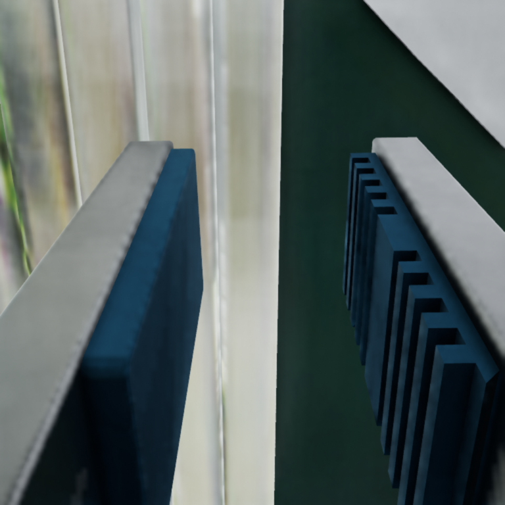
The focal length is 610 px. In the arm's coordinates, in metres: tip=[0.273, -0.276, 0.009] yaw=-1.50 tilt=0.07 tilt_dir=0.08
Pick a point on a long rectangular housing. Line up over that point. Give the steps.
Long rectangular housing: pixel (252, 131)
Spot straight below the gripper: (269, 170)
Gap right in the picture ≈ -0.003 m
Gap up in the picture ≈ 0.007 m
Picture right, in the arm's axes = (cos(yaw), sin(yaw)) = (cos(-1.50), sin(-1.50)) = (0.071, -0.997)
Picture up, in the arm's axes = (-sin(yaw), cos(yaw)) = (0.997, 0.071)
Move = gap right × picture right + gap up × picture up = -0.003 × (0.071, -0.997) + 0.007 × (0.997, 0.071) = (0.007, 0.003) m
New position = tip + move = (0.273, -0.276) + (0.007, 0.003) = (0.280, -0.273) m
Length of the move = √(0.007² + 0.003²) = 0.008 m
Lined up before moving (within 0.02 m)? 0.008 < 0.02, so yes
